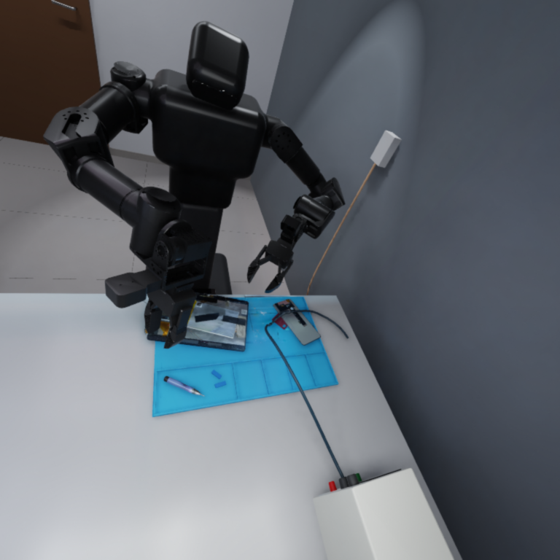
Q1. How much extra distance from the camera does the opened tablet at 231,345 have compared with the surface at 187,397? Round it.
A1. Around 11 cm

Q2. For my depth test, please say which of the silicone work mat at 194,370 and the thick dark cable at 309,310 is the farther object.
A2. The thick dark cable

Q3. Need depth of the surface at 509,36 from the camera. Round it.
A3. Around 73 cm

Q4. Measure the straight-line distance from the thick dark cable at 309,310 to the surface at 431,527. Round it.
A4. Around 53 cm

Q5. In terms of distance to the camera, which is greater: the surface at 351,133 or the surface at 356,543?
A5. The surface at 351,133

